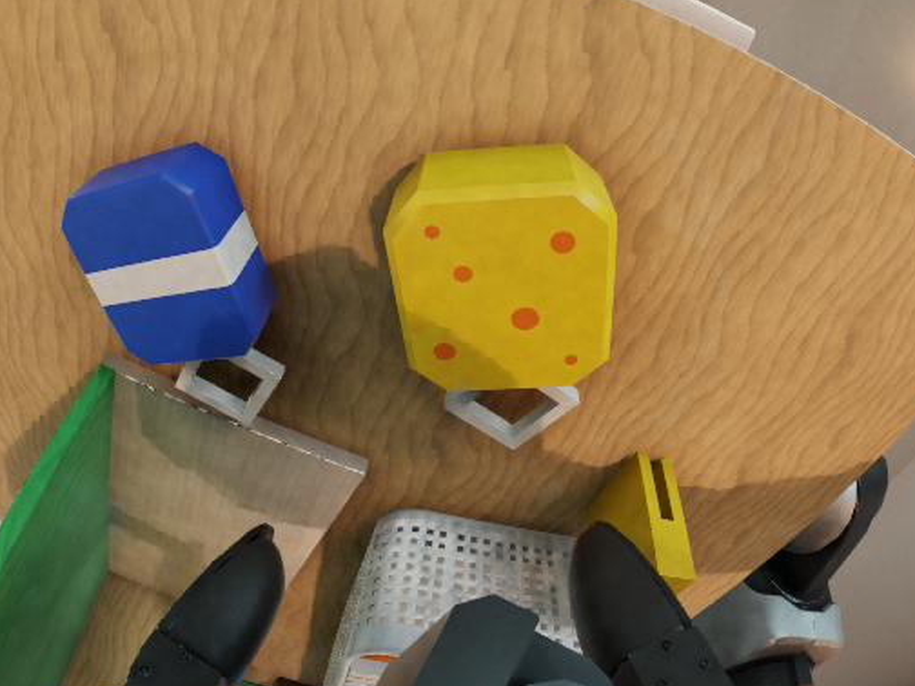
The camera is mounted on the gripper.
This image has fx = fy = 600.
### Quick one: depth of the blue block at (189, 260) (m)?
Its depth is about 0.128 m.

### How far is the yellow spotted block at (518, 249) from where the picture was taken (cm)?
That's 11.4 cm.

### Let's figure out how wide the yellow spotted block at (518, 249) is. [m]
Maybe 0.045 m.

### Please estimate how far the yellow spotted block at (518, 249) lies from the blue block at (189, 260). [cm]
Looks like 7.3 cm.

